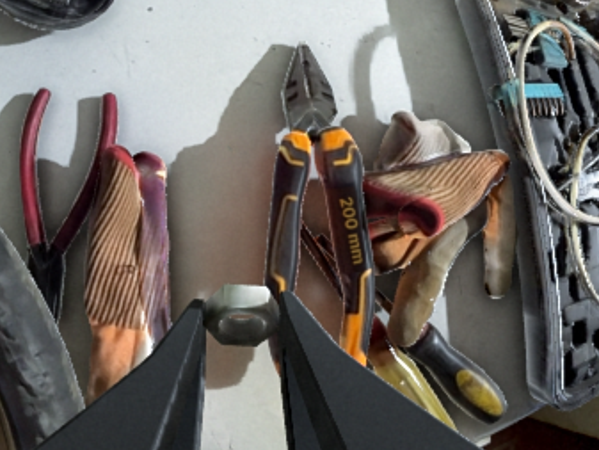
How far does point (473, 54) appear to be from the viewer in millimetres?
302

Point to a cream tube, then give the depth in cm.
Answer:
(519, 64), 24.9 cm

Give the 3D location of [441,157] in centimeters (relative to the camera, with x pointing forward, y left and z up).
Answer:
(26.8, -9.4, 4.3)

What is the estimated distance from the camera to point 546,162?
28.2 centimetres

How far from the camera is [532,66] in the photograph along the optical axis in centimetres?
29.2

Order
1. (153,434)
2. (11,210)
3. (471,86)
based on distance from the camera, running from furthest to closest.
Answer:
(471,86)
(11,210)
(153,434)

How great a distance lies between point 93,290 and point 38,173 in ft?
0.29

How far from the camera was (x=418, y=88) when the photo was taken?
295 millimetres

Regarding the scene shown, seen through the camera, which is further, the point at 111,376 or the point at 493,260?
the point at 493,260

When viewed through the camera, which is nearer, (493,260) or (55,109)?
(55,109)

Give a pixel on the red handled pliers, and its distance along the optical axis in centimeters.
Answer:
(38, 260), 21.3 centimeters

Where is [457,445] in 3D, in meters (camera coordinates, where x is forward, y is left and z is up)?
(0.049, -0.021, -0.029)

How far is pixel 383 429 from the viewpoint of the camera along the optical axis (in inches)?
2.10

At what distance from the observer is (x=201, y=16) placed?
264 mm

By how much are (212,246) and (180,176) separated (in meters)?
0.05

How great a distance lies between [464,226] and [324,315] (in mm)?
105

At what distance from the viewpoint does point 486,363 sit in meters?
0.28

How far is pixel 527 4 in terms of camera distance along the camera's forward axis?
0.30 m

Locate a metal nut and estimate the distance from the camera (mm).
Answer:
[256,303], 102 mm

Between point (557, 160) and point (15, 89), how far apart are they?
0.40 m
